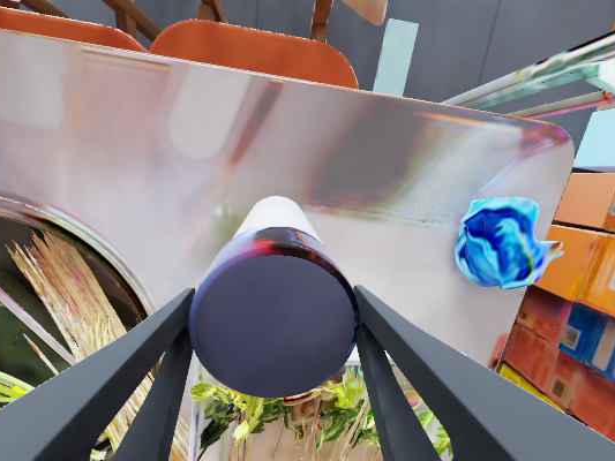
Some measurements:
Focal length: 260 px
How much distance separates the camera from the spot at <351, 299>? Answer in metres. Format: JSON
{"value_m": 0.097}
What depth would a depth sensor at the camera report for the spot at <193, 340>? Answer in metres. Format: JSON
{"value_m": 0.093}
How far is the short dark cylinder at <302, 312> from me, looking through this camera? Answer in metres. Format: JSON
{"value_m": 0.095}
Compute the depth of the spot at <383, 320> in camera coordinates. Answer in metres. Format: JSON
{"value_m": 0.081}
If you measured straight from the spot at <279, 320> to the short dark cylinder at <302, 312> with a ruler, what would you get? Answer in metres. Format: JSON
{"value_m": 0.009}
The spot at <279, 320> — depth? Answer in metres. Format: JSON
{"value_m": 0.095}
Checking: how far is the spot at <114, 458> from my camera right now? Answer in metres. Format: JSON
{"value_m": 0.070}
